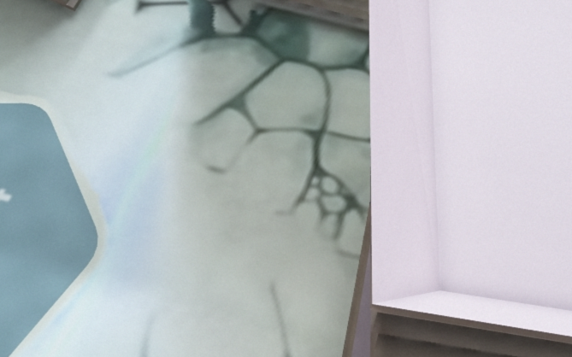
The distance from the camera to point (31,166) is 249 mm.
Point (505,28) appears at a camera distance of 123 mm.
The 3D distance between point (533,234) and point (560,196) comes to 7 mm.
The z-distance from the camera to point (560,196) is 106 mm.
